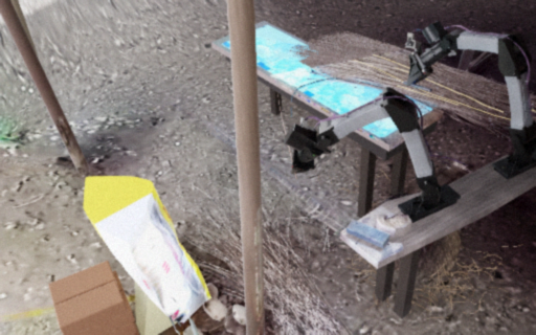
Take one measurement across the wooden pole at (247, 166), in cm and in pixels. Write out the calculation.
Physical span ≈ 6.7 cm
Edge pixels: (237, 167), (260, 166)
Span in pixels = √((260 − 237)² + (167 − 166)²) = 23 px
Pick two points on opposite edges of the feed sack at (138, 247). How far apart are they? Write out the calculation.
Physical span ≈ 22.6 cm
Edge pixels: (116, 258), (175, 231)
Span in pixels = √((175 − 116)² + (258 − 231)²) = 65 px
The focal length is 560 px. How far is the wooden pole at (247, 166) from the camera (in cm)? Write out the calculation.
Distance from the camera = focal length × physical span ÷ span in pixels = 560 × 6.7 ÷ 23 = 163.1 cm
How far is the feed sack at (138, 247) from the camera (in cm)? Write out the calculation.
Distance from the camera = focal length × physical span ÷ span in pixels = 560 × 22.6 ÷ 65 = 194.7 cm
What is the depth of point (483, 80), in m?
2.367
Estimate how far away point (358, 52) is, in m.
2.604
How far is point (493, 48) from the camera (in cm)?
191.4
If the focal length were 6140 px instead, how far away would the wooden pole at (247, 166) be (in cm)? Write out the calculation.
Distance from the camera = focal length × physical span ÷ span in pixels = 6140 × 6.7 ÷ 23 = 1788.6 cm
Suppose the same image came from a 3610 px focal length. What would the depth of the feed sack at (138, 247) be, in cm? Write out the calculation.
Distance from the camera = focal length × physical span ÷ span in pixels = 3610 × 22.6 ÷ 65 = 1255.2 cm
